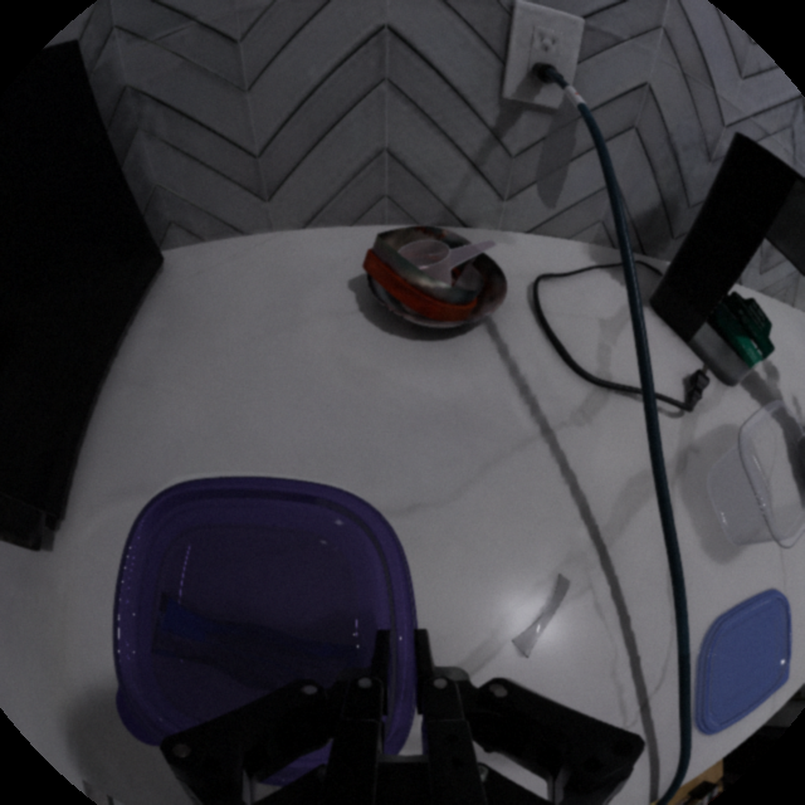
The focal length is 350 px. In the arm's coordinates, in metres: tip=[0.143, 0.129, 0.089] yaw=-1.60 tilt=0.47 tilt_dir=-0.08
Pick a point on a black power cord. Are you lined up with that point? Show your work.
Black power cord: pixel (580, 372)
Spot straight below the gripper: (402, 643)
Offset right in the picture ≈ 0.160 m
Offset up in the picture ≈ 0.196 m
Picture right, in the arm's axes = (cos(yaw), sin(yaw)) = (cos(-1.60), sin(-1.60)) = (-0.029, -1.000)
Picture up, in the arm's axes = (-sin(yaw), cos(yaw)) = (1.000, -0.029)
Move = offset right × picture right + offset up × picture up = 0.160 × (-0.029, -1.000) + 0.196 × (1.000, -0.029) = (0.191, -0.166) m
New position = tip + move = (0.143, 0.129) + (0.191, -0.166) = (0.334, -0.037) m
Length of the move = √(0.191² + (-0.166)²) = 0.253 m
Lined up (within 0.02 m)? 0.253 ≥ 0.02, so no
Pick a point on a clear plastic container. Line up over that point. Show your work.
Clear plastic container: pixel (775, 466)
Spot straight below the gripper: (402, 643)
Offset right in the picture ≈ 0.398 m
Offset up in the picture ≈ 0.079 m
Picture right, in the arm's axes = (cos(yaw), sin(yaw)) = (cos(-1.60), sin(-1.60)) = (-0.029, -1.000)
Picture up, in the arm's axes = (-sin(yaw), cos(yaw)) = (1.000, -0.029)
Move = offset right × picture right + offset up × picture up = 0.398 × (-0.029, -1.000) + 0.079 × (1.000, -0.029) = (0.067, -0.400) m
New position = tip + move = (0.143, 0.129) + (0.067, -0.400) = (0.210, -0.271) m
Length of the move = √(0.067² + (-0.400)²) = 0.406 m
Already lined up (within 0.02 m)? 0.406 ≥ 0.02, so no
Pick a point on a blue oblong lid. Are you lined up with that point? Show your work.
Blue oblong lid: pixel (717, 635)
Spot straight below the gripper: (402, 643)
Offset right in the picture ≈ 0.249 m
Offset up in the picture ≈ -0.054 m, ignoring height (the point only appears above the landing spot because of the viewpoint)
Picture right, in the arm's axes = (cos(yaw), sin(yaw)) = (cos(-1.60), sin(-1.60)) = (-0.029, -1.000)
Picture up, in the arm's axes = (-sin(yaw), cos(yaw)) = (1.000, -0.029)
Move = offset right × picture right + offset up × picture up = 0.249 × (-0.029, -1.000) + (-0.054) × (1.000, -0.029) = (-0.061, -0.247) m
New position = tip + move = (0.143, 0.129) + (-0.061, -0.247) = (0.082, -0.118) m
Length of the move = √((-0.061)² + (-0.247)²) = 0.254 m
Lined up (within 0.02 m)? 0.254 ≥ 0.02, so no
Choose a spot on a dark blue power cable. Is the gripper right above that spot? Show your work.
Dark blue power cable: pixel (554, 154)
Spot straight below the gripper: (402, 643)
Offset right in the picture ≈ 0.148 m
Offset up in the picture ≈ 0.369 m
Picture right, in the arm's axes = (cos(yaw), sin(yaw)) = (cos(-1.60), sin(-1.60)) = (-0.029, -1.000)
Picture up, in the arm's axes = (-sin(yaw), cos(yaw)) = (1.000, -0.029)
Move = offset right × picture right + offset up × picture up = 0.148 × (-0.029, -1.000) + 0.369 × (1.000, -0.029) = (0.365, -0.159) m
New position = tip + move = (0.143, 0.129) + (0.365, -0.159) = (0.508, -0.030) m
Length of the move = √(0.365² + (-0.159)²) = 0.398 m
Lined up (within 0.02 m)? 0.398 ≥ 0.02, so no
